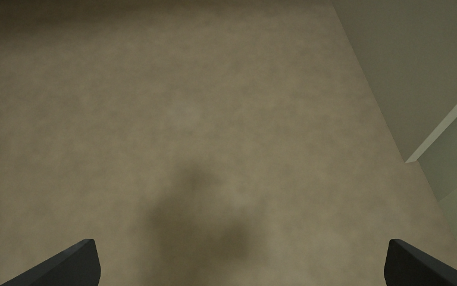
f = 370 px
Question: How far are the pincers' tips from point (217,250)? (in meters) Answer in JSON.
Answer: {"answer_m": 0.424}

Question: Check the distance from my fingertips to point (257,238). (in meters) Answer in JSON.
Answer: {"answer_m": 0.428}

Question: Tell me the end-effector-frame translation to point (231,274). (in meters) Answer in JSON. Count right and up and forward as positive.
Answer: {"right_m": -0.009, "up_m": -0.297, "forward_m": 0.293}

